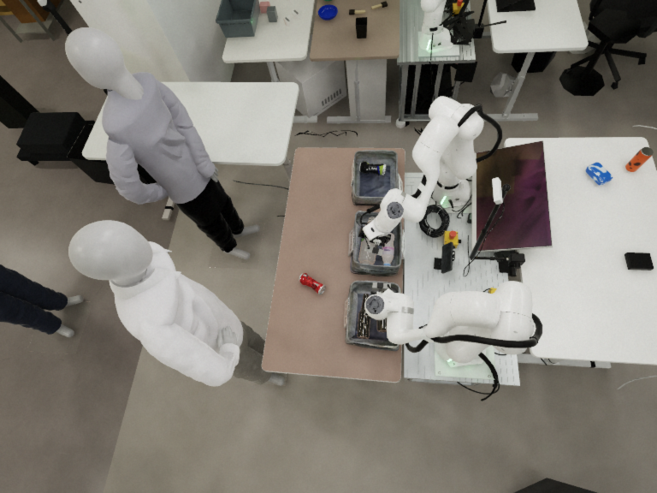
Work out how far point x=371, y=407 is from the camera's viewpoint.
approximately 2.42 meters
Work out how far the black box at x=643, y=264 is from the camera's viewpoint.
approximately 1.82 meters
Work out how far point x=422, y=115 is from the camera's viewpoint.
approximately 3.15 meters
